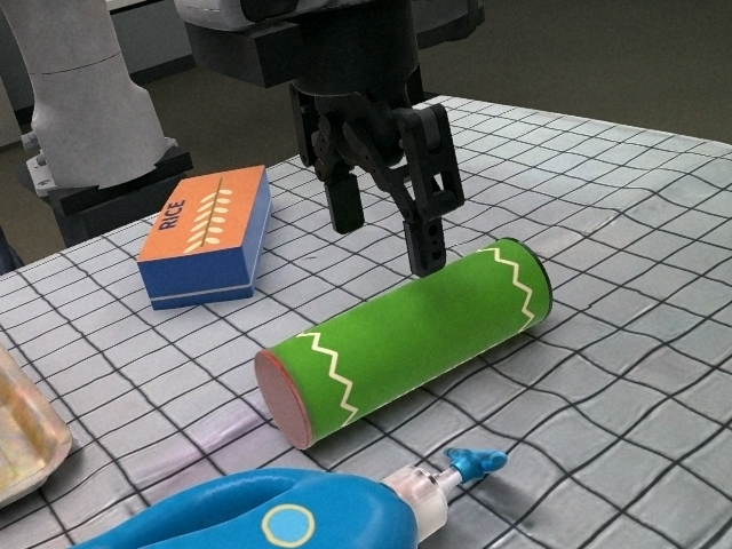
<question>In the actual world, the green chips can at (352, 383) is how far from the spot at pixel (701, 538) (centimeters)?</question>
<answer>21.2</answer>
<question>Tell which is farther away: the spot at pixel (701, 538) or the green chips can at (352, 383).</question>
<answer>green chips can at (352, 383)</answer>
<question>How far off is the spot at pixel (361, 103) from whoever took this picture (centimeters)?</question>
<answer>48.6</answer>
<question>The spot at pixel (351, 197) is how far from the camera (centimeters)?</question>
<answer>57.9</answer>
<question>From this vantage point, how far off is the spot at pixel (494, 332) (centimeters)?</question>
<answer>58.4</answer>
